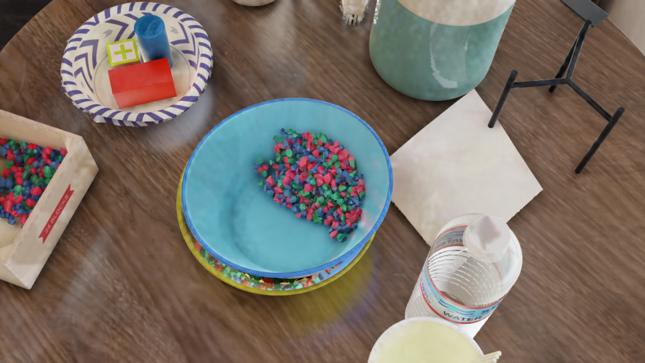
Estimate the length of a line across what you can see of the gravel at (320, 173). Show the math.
Real size ≈ 7.4 cm
Opposite edges: (295, 214), (339, 144)
Size in the image = √((339 - 295)² + (214 - 144)²) = 83 px
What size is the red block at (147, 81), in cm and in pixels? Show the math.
Real size ≈ 6.0 cm
Opposite edges: (111, 90), (172, 76)
Size in the image = √((172 - 111)² + (90 - 76)²) = 63 px
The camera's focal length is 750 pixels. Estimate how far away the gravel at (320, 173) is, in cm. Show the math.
Distance = focal length × real size / size in the image = 750 × 7.4 / 83 = 66.9 cm
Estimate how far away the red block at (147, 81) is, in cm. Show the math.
Distance = focal length × real size / size in the image = 750 × 6.0 / 63 = 71.4 cm
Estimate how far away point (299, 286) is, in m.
0.62
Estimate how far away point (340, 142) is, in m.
0.67
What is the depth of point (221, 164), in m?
0.67
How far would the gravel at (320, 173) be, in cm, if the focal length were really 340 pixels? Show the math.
Distance = focal length × real size / size in the image = 340 × 7.4 / 83 = 30.3 cm
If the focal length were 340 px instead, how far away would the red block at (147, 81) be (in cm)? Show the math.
Distance = focal length × real size / size in the image = 340 × 6.0 / 63 = 32.4 cm
